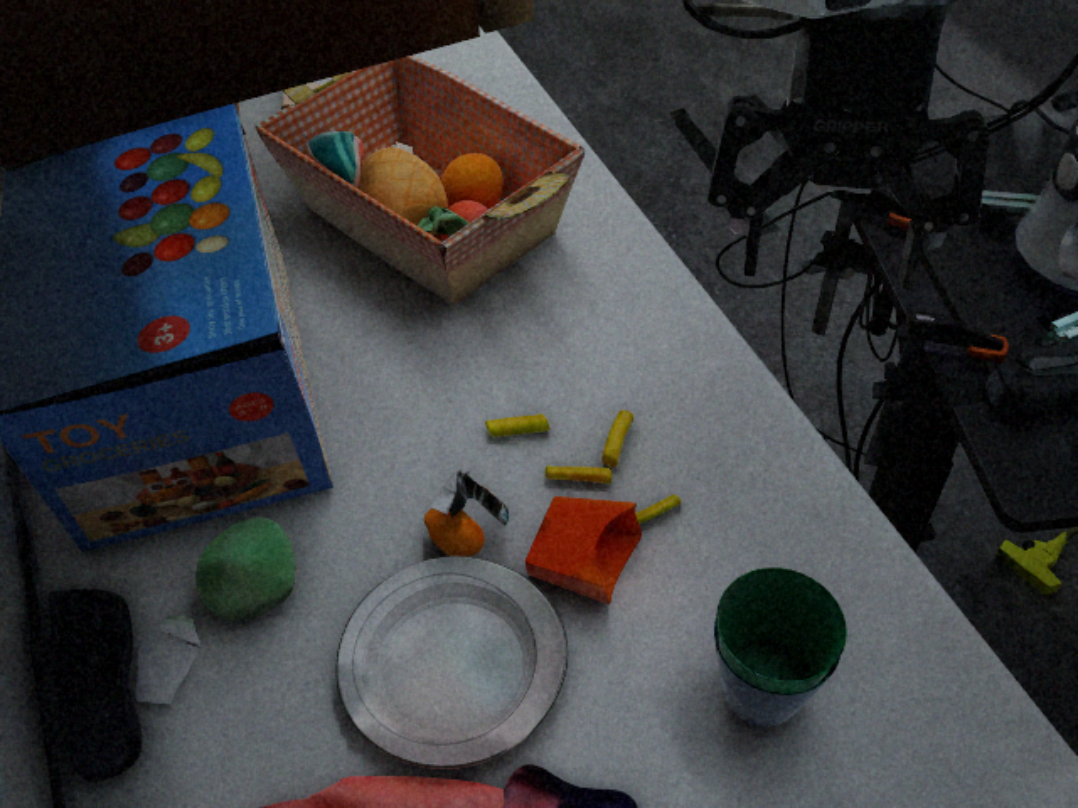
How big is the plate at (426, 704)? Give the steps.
Physical span ≈ 15.9 cm
Opposite edges: (336, 663), (567, 663)
Span in pixels = 567 - 336 = 231 px
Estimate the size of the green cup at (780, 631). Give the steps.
Physical span ≈ 8.1 cm
Opposite edges: (731, 582), (825, 675)
Span in pixels = √((825 - 731)² + (675 - 582)²) = 132 px
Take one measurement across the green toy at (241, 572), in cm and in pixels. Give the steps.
Physical span ≈ 7.3 cm
Opposite edges: (198, 594), (293, 547)
Span in pixels = √((293 - 198)² + (594 - 547)²) = 106 px
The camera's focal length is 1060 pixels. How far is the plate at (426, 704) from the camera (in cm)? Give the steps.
Depth = focal length · physical span / span in pixels = 1060 · 15.9 / 231 = 73.0 cm
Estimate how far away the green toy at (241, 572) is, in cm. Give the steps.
Depth = focal length · physical span / span in pixels = 1060 · 7.3 / 106 = 73.0 cm
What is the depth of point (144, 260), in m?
0.768
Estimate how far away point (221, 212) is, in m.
0.794
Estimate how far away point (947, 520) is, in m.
1.844
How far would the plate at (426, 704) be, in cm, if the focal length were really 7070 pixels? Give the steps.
Depth = focal length · physical span / span in pixels = 7070 · 15.9 / 231 = 486.6 cm
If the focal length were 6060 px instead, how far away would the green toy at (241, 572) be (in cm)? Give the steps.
Depth = focal length · physical span / span in pixels = 6060 · 7.3 / 106 = 417.3 cm
